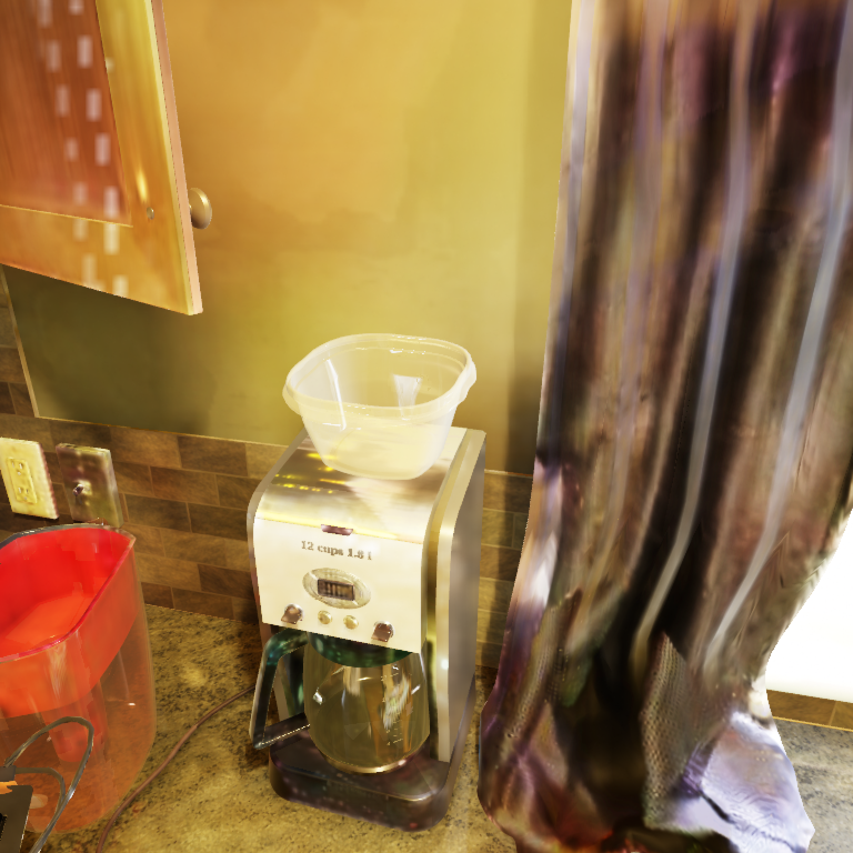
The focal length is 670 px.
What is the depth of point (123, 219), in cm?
51.4
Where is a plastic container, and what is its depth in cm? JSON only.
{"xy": [410, 381], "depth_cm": 67.6}
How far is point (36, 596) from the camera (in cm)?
72.5
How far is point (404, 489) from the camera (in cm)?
58.5
